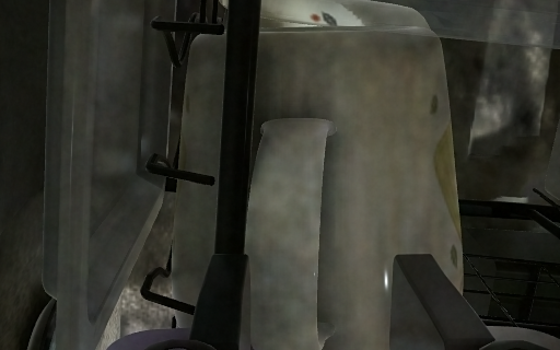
### Operator question: how far should I jog the arm left/right and up/down to center on the point at [278, 93]? Measure in cm.
0.9 centimetres left, then 3.6 centimetres up

### Operator question: how far should I jog the arm left/right and up/down to center on the point at [234, 226]? Measure in cm.
2.0 centimetres left, then 0.5 centimetres up

### How close are the fingertips to the point at [384, 260], distance-wise? Measure in cm.
6.1 centimetres

